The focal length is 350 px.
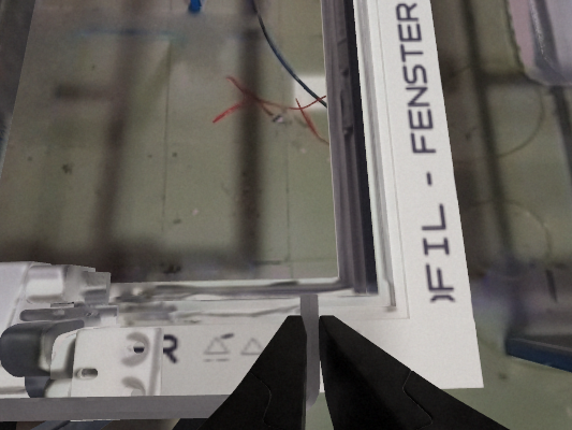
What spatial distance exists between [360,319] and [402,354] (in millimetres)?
32

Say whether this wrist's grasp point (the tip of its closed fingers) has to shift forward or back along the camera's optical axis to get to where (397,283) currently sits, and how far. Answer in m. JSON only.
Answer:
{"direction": "forward", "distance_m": 0.122}

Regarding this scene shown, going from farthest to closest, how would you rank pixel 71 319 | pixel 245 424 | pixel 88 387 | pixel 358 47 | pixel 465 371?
pixel 358 47 → pixel 465 371 → pixel 71 319 → pixel 88 387 → pixel 245 424

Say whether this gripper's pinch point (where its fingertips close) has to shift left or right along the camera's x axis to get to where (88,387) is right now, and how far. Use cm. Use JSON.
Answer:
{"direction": "left", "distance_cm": 9.8}

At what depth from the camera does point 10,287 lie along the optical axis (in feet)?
0.594

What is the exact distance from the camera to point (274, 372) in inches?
2.60

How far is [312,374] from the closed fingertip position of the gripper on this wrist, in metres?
0.011

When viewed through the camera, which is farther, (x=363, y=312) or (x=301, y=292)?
(x=301, y=292)

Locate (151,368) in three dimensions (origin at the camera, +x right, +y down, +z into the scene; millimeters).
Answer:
(-63, 72, 165)

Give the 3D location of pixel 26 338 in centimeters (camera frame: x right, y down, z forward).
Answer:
(-12.2, 5.8, 16.3)

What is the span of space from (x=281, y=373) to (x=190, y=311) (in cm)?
17.0

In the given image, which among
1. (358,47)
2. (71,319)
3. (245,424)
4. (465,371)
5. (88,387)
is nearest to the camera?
(245,424)

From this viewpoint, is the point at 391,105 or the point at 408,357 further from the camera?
the point at 391,105

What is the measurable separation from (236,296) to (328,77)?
21.3cm

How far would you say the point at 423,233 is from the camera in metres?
0.230

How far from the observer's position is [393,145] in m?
0.242

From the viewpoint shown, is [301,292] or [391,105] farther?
[301,292]

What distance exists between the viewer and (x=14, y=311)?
0.176 metres

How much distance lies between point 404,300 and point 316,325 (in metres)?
0.141

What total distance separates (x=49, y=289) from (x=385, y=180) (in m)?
0.209

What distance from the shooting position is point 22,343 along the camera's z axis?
162mm

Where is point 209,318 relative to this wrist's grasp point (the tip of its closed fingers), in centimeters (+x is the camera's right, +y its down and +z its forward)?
(-5.3, 3.0, 11.4)

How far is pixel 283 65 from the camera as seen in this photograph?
48.78 inches

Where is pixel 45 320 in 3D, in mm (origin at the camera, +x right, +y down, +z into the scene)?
(-123, 54, 178)

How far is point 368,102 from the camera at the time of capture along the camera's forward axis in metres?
0.261

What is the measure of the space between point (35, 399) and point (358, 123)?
0.265 m

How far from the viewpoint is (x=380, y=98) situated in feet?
0.821
